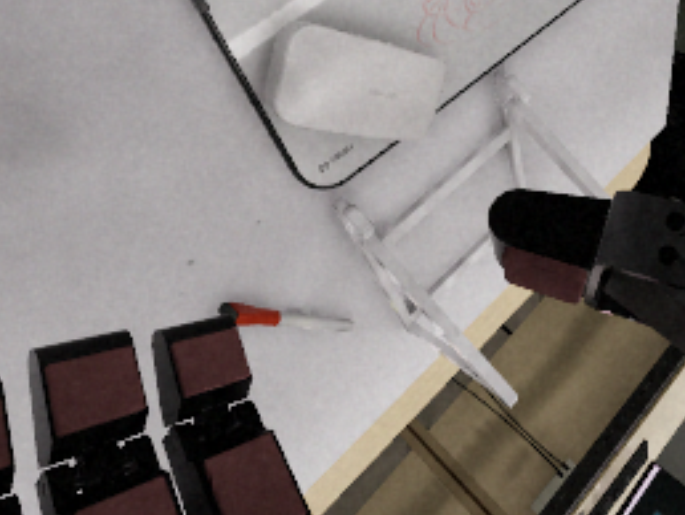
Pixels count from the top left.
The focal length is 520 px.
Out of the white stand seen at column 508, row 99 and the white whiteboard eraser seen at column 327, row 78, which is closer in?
The white whiteboard eraser.
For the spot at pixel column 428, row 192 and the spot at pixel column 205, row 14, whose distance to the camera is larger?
The spot at pixel column 428, row 192.
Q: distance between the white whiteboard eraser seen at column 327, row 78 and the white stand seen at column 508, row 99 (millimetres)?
192mm.
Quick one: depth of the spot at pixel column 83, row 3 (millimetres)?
233mm.
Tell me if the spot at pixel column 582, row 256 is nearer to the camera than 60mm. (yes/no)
No.
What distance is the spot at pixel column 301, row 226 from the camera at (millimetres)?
365mm.
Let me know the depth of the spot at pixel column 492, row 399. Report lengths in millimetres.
1754mm.
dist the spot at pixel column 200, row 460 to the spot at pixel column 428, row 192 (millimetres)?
287mm.
